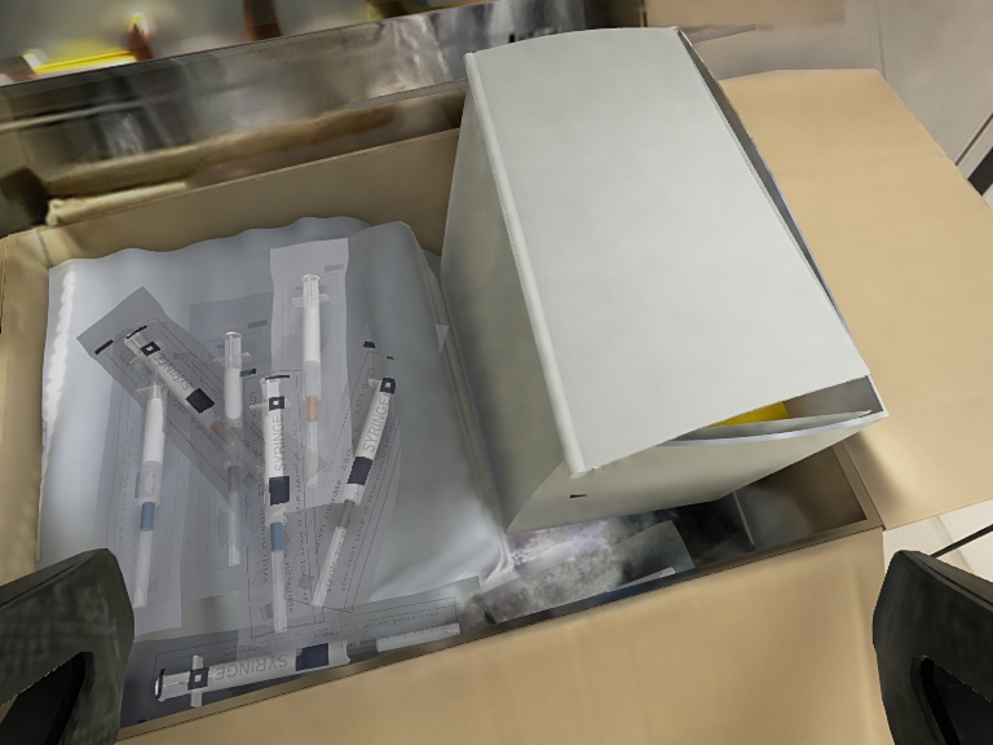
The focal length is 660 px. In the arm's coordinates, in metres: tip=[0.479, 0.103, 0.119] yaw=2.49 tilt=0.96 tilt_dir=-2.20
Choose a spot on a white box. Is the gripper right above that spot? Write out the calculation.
White box: pixel (631, 261)
Going straight down, the gripper lands at: (516, 709)
Error right in the image ≈ 0.047 m
Error up in the image ≈ 0.145 m
Image right, in the arm's axes = (cos(yaw), sin(yaw)) = (cos(2.49), sin(2.49)) = (-0.795, 0.606)
Image up, in the arm's axes = (-sin(yaw), cos(yaw)) = (-0.606, -0.795)
Move = error right × image right + error up × image up = 0.047 × (-0.795, 0.606) + 0.145 × (-0.606, -0.795) = (-0.125, -0.087) m
Target = tip + move = (0.479, 0.103) + (-0.125, -0.087) = (0.354, 0.016) m
Distance to move = √((-0.125)² + (-0.087)²) = 0.152 m
Lined up (within 0.02 m)? 0.152 ≥ 0.02, so no
